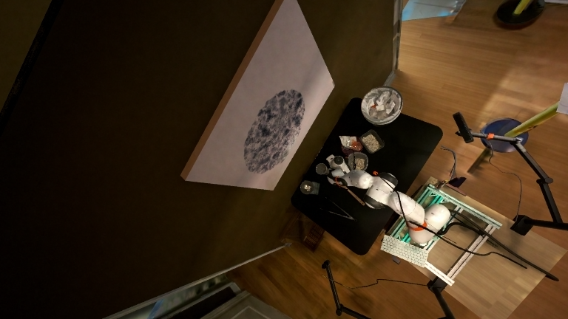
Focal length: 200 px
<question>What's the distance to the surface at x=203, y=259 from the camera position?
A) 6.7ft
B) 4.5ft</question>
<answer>B) 4.5ft</answer>
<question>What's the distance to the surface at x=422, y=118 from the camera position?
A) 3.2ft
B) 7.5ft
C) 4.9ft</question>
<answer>B) 7.5ft</answer>
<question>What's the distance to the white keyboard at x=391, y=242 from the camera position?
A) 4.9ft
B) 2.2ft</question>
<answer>A) 4.9ft</answer>
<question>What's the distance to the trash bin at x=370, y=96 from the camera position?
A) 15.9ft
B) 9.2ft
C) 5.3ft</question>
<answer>C) 5.3ft</answer>
